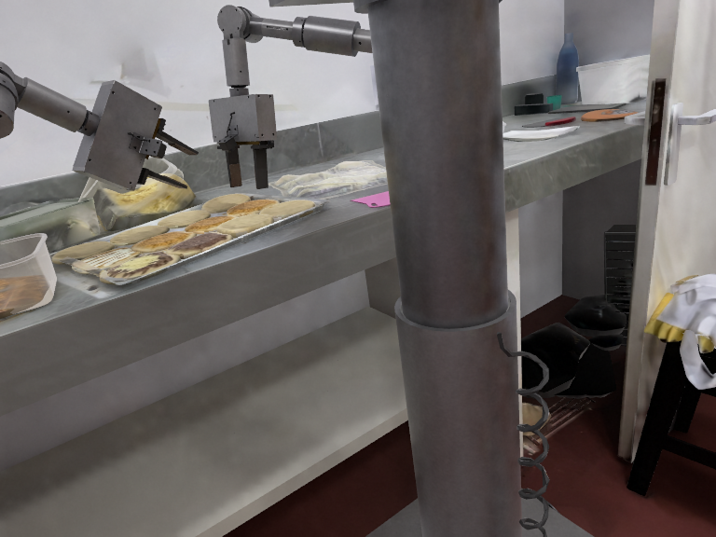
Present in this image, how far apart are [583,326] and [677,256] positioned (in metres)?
0.57

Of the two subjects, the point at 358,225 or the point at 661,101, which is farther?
the point at 661,101

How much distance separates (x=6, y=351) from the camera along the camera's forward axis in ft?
2.02

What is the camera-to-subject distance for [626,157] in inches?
53.69

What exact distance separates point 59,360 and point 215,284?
0.22 metres

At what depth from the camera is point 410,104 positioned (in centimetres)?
51.6

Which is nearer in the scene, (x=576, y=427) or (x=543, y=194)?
(x=543, y=194)

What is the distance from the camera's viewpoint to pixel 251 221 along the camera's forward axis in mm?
889

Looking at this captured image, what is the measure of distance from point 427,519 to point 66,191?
1012mm

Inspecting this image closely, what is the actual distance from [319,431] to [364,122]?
925 millimetres

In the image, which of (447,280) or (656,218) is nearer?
(447,280)

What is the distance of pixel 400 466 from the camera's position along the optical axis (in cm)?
154.8

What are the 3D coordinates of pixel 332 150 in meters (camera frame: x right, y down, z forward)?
(-0.077, -0.355, 1.510)

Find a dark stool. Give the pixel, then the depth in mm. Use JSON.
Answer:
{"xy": [658, 422], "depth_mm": 1253}

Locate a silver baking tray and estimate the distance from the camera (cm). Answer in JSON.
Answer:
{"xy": [292, 218], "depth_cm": 90.7}

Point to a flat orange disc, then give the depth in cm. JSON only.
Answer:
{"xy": [610, 113], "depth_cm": 153.9}

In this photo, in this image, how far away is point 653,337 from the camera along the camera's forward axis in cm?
130.9

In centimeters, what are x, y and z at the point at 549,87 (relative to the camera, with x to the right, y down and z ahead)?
(77.8, -73.6, 203.9)

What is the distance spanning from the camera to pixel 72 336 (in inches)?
25.75

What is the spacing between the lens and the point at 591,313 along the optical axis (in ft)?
6.07

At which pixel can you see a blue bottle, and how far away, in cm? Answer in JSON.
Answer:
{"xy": [568, 86], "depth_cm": 199.3}

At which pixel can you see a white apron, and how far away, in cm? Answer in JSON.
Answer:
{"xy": [693, 329], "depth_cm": 112.1}
